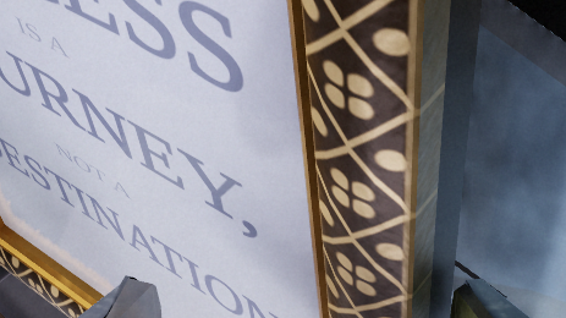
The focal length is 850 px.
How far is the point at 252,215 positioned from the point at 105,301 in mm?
40

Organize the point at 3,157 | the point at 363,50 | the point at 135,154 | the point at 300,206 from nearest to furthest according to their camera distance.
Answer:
the point at 363,50 < the point at 300,206 < the point at 135,154 < the point at 3,157

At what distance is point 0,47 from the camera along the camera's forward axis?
0.624 ft

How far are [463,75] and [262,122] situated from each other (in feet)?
0.13

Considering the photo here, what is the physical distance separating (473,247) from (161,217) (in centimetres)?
6.9

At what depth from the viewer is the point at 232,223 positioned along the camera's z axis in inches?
6.71

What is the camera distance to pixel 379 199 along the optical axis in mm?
117

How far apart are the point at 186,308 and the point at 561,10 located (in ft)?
0.44

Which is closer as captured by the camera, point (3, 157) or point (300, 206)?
point (300, 206)

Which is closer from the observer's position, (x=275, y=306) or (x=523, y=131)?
(x=523, y=131)

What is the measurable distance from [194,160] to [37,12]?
0.140ft

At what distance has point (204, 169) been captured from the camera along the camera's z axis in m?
0.16

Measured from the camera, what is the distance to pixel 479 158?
0.532ft

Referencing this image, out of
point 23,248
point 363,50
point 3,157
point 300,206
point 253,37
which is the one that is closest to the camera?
point 363,50

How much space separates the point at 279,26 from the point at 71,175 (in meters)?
0.11

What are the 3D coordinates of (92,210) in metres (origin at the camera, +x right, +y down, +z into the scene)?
(-0.049, 0.013, 0.221)

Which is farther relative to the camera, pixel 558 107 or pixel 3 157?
pixel 3 157

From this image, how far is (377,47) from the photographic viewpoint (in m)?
0.10

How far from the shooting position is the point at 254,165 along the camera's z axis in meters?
0.15

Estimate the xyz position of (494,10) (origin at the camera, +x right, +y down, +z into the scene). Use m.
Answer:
(0.034, -0.024, 0.137)

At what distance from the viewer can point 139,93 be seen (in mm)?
160

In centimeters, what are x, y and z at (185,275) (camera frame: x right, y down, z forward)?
(-2.4, 2.8, 20.7)

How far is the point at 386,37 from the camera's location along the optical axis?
96 millimetres
